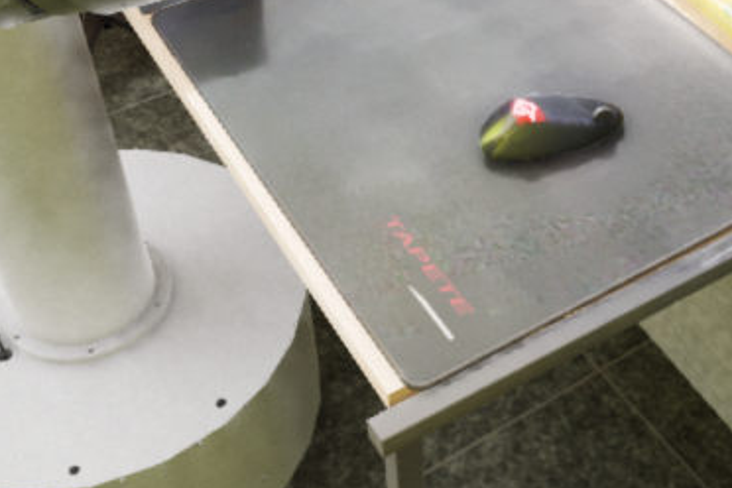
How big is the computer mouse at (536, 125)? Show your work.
Real span ≈ 11.4 cm
Edges: (480, 130), (623, 119)
Span in pixels = √((623 - 480)² + (130 - 119)²) = 143 px
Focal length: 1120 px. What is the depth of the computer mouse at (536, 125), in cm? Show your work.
Distance = focal length × real span / span in pixels = 1120 × 11.4 / 143 = 89.3 cm
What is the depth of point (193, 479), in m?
1.228
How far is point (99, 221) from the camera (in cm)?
116.8
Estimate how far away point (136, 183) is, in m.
1.463
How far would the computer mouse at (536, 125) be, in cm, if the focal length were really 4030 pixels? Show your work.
Distance = focal length × real span / span in pixels = 4030 × 11.4 / 143 = 321.3 cm
